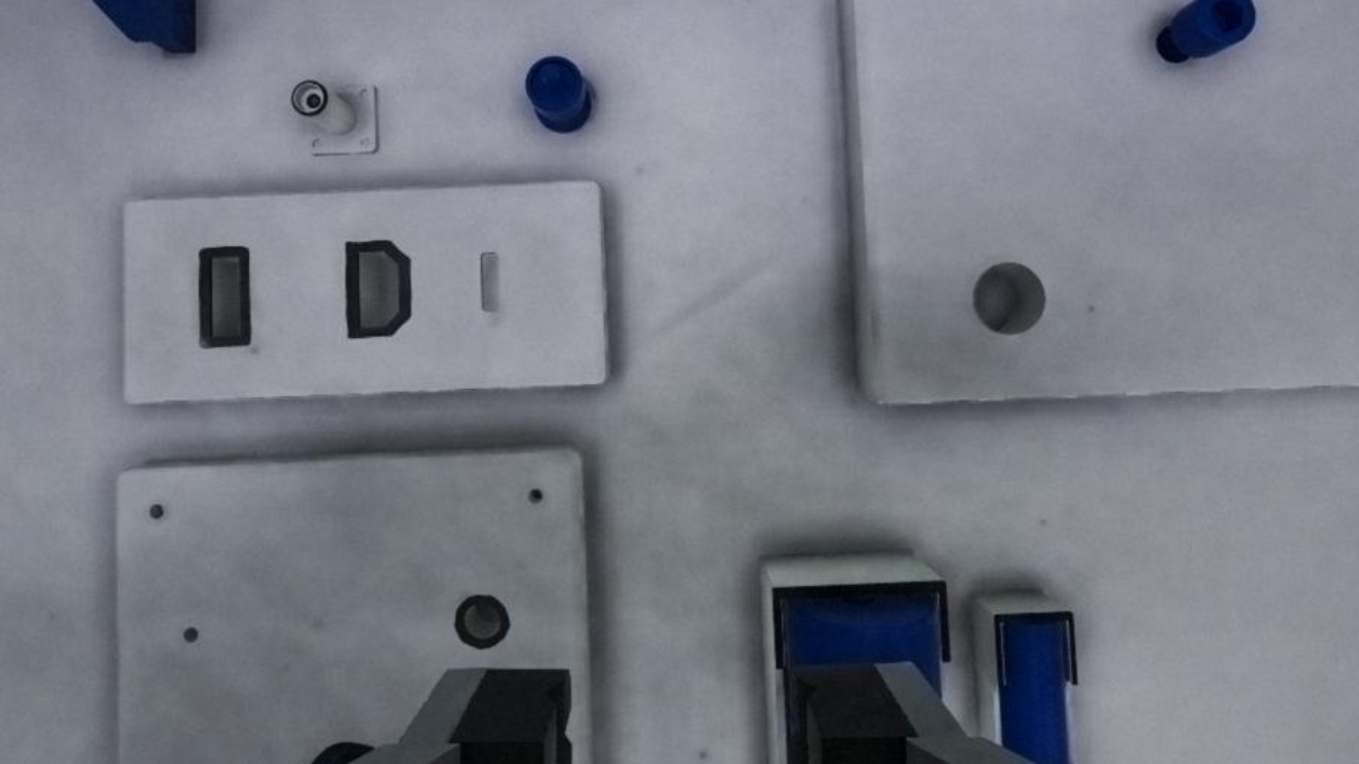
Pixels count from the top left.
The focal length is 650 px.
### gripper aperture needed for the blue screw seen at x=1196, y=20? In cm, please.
1.3 centimetres.

